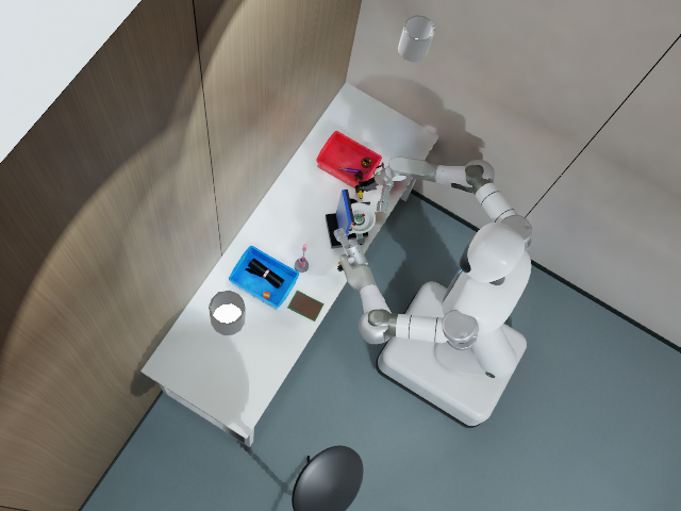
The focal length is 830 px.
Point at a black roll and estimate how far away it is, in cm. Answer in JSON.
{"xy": [276, 282], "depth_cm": 343.5}
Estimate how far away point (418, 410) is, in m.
4.007
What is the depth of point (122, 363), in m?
3.005
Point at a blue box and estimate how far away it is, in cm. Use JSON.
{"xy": [243, 277], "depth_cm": 347.0}
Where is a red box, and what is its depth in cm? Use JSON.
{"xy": [335, 148], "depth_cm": 371.7}
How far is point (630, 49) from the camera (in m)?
2.740
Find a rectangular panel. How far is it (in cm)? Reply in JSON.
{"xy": [304, 309], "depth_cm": 345.2}
